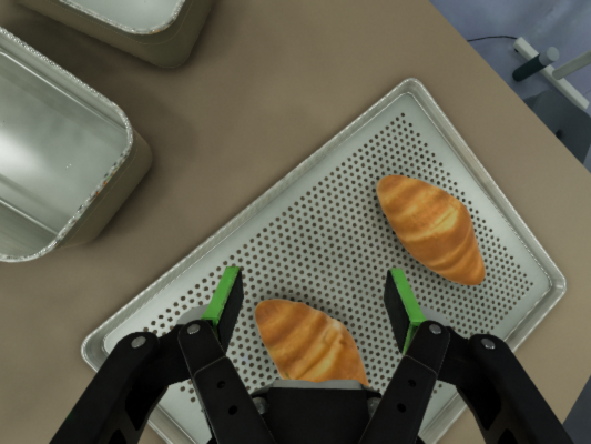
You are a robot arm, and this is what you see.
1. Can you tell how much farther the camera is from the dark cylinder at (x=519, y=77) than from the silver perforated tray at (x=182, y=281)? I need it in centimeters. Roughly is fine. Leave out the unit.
101
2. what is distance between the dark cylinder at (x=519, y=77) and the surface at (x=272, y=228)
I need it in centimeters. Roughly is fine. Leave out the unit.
172
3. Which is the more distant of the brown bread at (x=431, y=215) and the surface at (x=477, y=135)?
surface at (x=477, y=135)
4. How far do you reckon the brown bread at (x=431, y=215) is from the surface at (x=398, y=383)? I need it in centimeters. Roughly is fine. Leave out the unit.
19
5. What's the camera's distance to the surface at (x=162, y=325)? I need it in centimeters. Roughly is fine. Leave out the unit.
25
